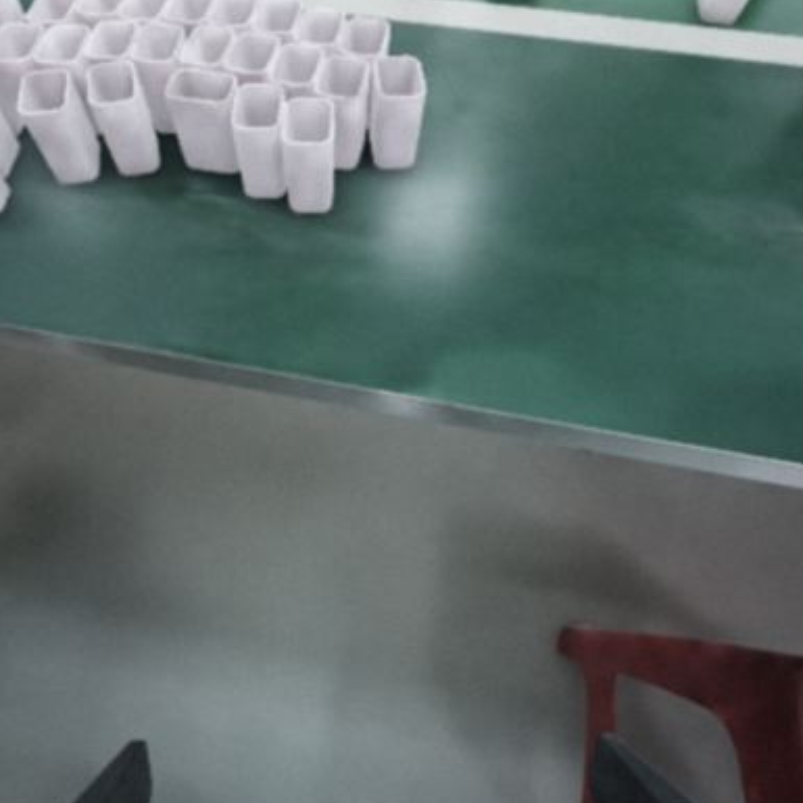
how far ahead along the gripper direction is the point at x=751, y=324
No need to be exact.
Close to 24 centimeters.

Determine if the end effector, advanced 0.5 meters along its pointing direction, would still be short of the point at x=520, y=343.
no

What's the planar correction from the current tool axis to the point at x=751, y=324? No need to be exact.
The sideways and vertical offset from the gripper's axis to the point at x=751, y=324 is 24 centimeters right and 4 centimeters up.

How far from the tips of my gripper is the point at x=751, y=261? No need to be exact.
My estimate: 39 centimeters.

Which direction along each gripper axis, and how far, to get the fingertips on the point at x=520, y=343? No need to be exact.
The gripper should go 10 centimeters right, 3 centimeters up and 23 centimeters forward.

